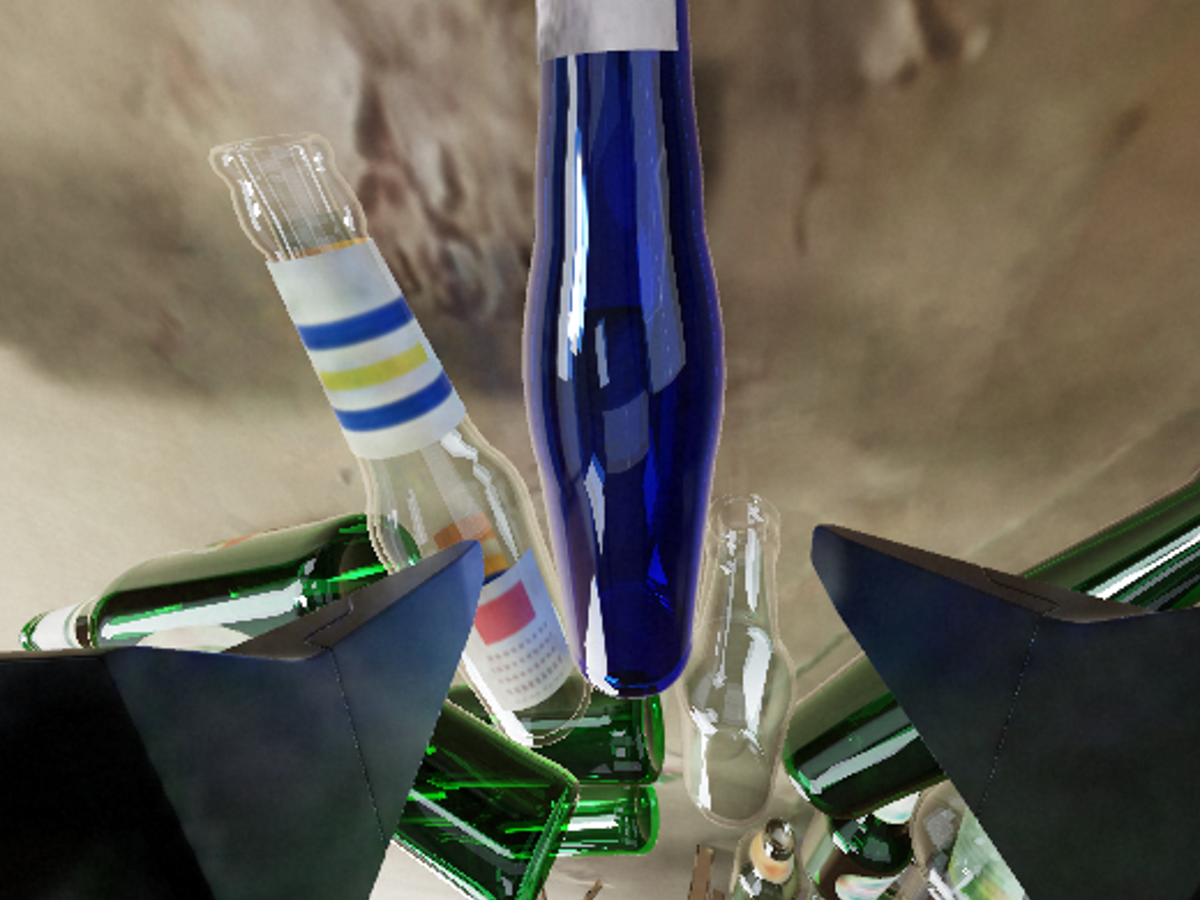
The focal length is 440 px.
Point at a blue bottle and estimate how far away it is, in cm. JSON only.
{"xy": [610, 282], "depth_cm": 9.7}
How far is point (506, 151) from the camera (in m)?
0.129
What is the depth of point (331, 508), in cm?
23.1
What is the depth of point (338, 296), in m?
0.115
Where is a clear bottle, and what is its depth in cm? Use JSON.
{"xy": [305, 204], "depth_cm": 10.4}
